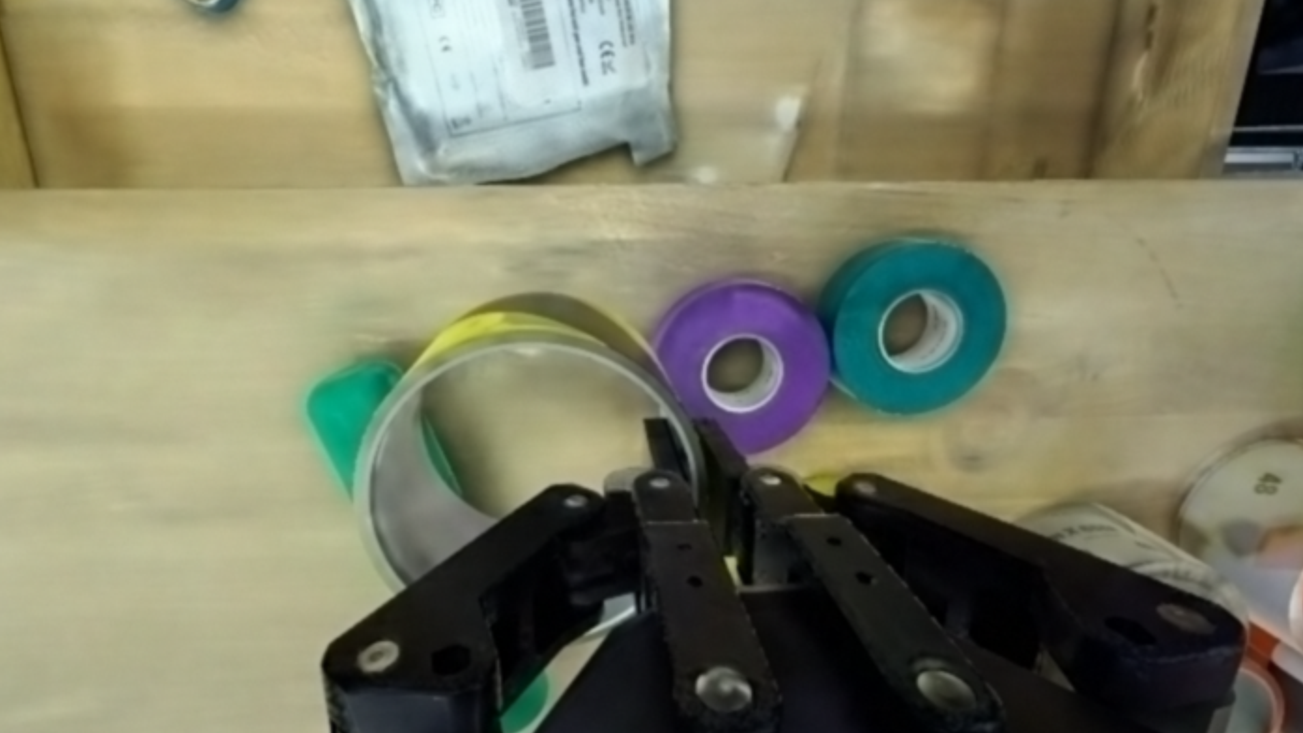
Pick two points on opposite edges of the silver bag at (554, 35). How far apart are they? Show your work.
Actual span ≈ 18.2 cm
Edges: (372, 75), (669, 10)
Apparent span = √((669 - 372)² + (75 - 10)²) = 304 px
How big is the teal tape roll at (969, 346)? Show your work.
Actual span ≈ 7.3 cm
Edges: (828, 343), (1005, 303)
Apparent span = √((1005 - 828)² + (343 - 303)²) = 181 px
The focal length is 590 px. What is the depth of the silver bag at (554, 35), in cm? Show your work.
Depth = focal length · actual span / apparent span = 590 · 18.2 / 304 = 35.3 cm
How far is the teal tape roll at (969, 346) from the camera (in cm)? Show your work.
Depth = focal length · actual span / apparent span = 590 · 7.3 / 181 = 23.8 cm
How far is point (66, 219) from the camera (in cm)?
22.9
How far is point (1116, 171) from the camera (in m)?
0.375
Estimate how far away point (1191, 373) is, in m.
0.273
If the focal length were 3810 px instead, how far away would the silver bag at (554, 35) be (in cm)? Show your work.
Depth = focal length · actual span / apparent span = 3810 · 18.2 / 304 = 228.1 cm
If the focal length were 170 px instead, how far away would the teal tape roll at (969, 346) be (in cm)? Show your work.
Depth = focal length · actual span / apparent span = 170 · 7.3 / 181 = 6.9 cm
